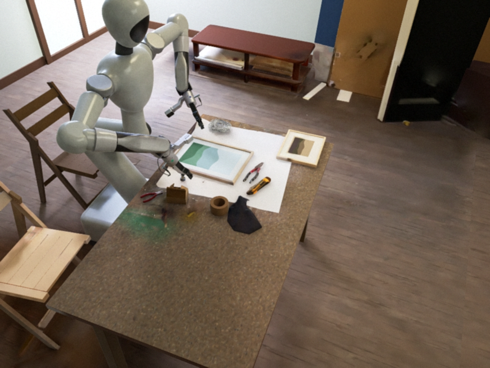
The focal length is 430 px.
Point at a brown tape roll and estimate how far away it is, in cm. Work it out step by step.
Location: (225, 209)
Opposite edges: (219, 196), (219, 216)
Apparent size = 216 - 196 = 20 px
Real size: about 9.5 cm
Depth = focal length * real size / apparent size = 430 * 9.5 / 20 = 204.2 cm
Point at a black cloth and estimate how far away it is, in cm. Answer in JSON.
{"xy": [245, 220], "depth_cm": 191.3}
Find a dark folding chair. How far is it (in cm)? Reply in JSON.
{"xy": [65, 158], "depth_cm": 273.5}
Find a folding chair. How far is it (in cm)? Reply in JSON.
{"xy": [34, 279], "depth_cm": 201.4}
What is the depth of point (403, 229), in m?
2.892
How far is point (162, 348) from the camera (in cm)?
146.6
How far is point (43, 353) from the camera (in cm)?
218.6
